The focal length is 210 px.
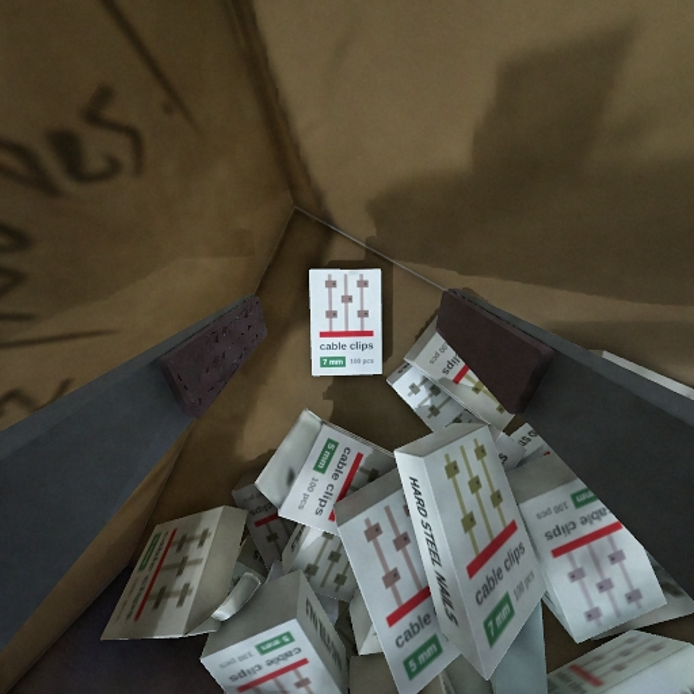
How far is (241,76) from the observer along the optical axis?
87 mm

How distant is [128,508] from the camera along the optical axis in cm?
16.4

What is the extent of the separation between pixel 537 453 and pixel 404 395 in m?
0.112

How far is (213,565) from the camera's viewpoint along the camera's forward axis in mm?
143

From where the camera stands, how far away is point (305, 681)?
0.441 feet

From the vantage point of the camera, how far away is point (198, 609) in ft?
0.421

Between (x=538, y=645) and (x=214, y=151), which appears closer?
(x=214, y=151)

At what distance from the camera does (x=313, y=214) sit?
19.1 centimetres

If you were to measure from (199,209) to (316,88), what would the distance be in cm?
7.3

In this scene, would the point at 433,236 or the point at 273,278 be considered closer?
the point at 433,236

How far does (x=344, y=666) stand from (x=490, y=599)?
0.490 ft

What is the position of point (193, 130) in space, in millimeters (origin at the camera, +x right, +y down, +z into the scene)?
(-61, -85, 81)

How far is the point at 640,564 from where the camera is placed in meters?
0.127

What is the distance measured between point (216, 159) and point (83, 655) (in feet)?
1.153

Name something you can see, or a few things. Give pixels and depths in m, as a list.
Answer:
- small white cable clip box (342, 324): 0.178 m
- small carton (454, 490): 0.111 m

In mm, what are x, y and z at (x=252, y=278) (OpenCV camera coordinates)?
(-83, -61, 182)

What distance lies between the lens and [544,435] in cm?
4.7

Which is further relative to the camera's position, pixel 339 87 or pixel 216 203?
pixel 216 203
